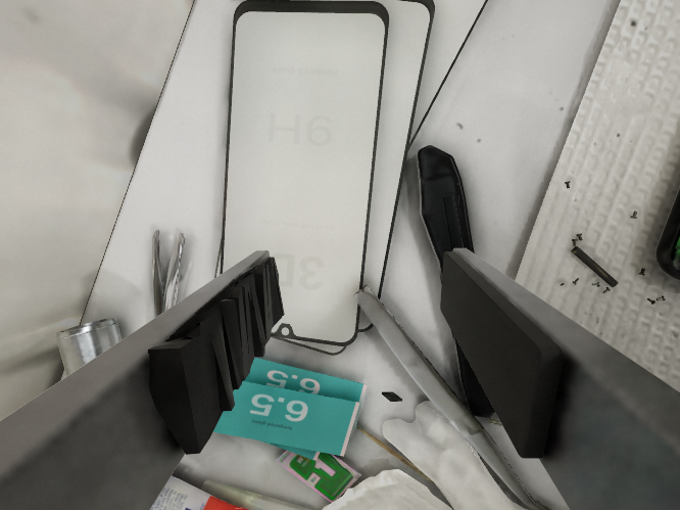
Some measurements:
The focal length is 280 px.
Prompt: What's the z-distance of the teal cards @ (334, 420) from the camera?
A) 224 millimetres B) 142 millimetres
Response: B)

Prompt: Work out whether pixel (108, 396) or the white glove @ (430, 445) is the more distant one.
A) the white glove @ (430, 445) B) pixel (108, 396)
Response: A)

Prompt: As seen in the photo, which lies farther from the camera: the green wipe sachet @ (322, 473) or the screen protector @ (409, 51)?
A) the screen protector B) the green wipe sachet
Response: B)

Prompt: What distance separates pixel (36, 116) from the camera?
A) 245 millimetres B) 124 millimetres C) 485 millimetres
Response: B)

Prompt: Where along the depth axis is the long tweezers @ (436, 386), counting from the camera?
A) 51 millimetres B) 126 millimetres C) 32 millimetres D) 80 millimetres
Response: B)

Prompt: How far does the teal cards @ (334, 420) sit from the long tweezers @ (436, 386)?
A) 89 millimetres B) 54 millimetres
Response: B)

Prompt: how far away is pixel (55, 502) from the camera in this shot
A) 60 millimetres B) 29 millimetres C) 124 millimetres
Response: B)

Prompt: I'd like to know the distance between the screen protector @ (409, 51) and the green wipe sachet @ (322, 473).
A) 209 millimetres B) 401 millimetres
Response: A)

